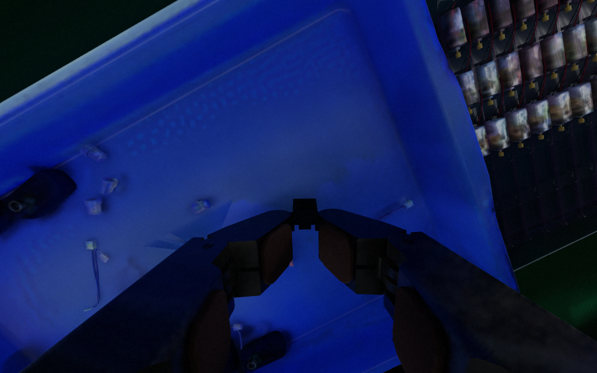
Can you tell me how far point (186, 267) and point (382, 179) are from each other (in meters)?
0.162

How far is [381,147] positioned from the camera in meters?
0.174

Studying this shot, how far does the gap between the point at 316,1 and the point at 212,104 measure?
105 mm

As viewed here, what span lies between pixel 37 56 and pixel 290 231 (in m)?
0.232

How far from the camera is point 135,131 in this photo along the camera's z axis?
0.158 m

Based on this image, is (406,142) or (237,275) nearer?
(237,275)

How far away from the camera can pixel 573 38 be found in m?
0.140

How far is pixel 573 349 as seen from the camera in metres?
0.044

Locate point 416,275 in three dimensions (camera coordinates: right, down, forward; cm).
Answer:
(4.1, 3.1, 6.9)

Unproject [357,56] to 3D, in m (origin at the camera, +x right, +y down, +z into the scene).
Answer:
(0.047, -0.105, 0.158)

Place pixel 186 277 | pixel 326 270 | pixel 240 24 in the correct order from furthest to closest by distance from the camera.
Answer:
pixel 326 270 > pixel 240 24 > pixel 186 277

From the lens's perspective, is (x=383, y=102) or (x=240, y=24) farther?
(x=383, y=102)

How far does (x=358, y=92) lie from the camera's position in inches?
6.44

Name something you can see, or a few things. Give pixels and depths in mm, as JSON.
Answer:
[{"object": "motor", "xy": [559, 108], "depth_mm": 149}]

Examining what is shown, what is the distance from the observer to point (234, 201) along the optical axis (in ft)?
0.571

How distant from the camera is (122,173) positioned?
163 millimetres

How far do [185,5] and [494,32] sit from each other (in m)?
0.205

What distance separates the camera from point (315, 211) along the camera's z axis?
0.130m
